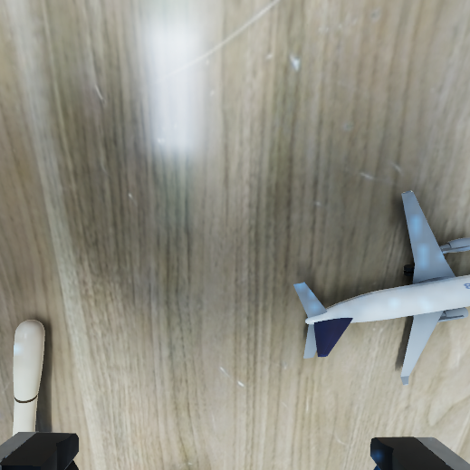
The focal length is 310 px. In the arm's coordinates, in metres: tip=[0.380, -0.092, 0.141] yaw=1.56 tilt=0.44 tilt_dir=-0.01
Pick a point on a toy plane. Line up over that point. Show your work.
Toy plane: at (433, 296)
Where the gripper would land: (223, 275)
Gap right in the image ≈ 0.109 m
Gap up in the image ≈ -0.001 m
Image right, in the arm's axes = (cos(yaw), sin(yaw)) = (cos(1.56), sin(1.56)) = (0.011, 1.000)
Image up, in the arm's axes = (-sin(yaw), cos(yaw)) = (-1.000, 0.011)
Move = gap right × image right + gap up × image up = 0.109 × (0.011, 1.000) + (-0.001) × (-1.000, 0.011) = (0.002, 0.109) m
New position = tip + move = (0.380, -0.092) + (0.002, 0.109) = (0.382, 0.017) m
Distance to move = √(0.002² + 0.109²) = 0.109 m
Lined up to begin with (within 0.02 m)? 0.109 ≥ 0.02, so no
